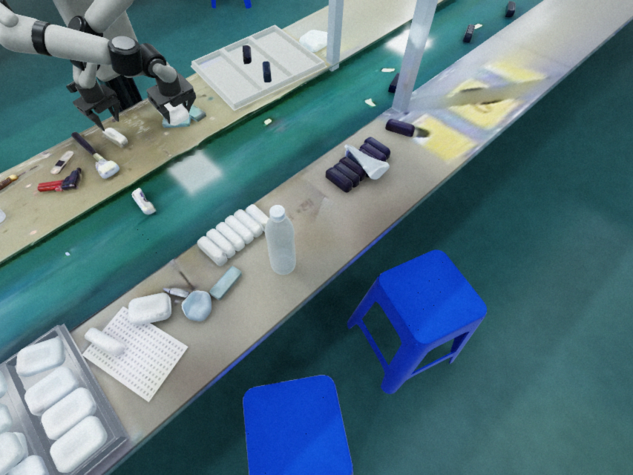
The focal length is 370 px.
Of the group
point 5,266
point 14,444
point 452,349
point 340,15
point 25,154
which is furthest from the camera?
point 25,154

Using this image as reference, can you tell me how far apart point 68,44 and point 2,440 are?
0.77 m

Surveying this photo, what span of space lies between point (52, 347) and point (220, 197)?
531 mm

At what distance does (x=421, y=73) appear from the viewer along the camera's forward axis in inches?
53.78

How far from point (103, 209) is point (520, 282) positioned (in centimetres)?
167.9

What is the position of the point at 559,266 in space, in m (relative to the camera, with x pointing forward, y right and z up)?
(1.749, 1.099, -0.130)

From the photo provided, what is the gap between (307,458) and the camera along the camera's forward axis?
2.962ft

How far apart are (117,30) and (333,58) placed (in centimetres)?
71.0

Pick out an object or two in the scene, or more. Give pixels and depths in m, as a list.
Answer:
- black handled mallet (102, 168): 1.016 m
- white sheet (145, 345): 0.783 m
- water bottle (284, 234): 0.740 m

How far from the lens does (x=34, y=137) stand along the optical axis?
7.033 ft

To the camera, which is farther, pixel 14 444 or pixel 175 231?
pixel 175 231

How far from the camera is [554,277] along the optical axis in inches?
67.56

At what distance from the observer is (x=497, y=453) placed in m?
1.34

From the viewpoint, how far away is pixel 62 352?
2.463 ft

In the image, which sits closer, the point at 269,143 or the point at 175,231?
the point at 175,231

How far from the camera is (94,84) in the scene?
37.39 inches

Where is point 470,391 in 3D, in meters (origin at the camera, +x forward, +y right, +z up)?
(1.446, 0.583, -0.587)

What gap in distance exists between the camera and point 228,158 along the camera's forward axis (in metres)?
1.11
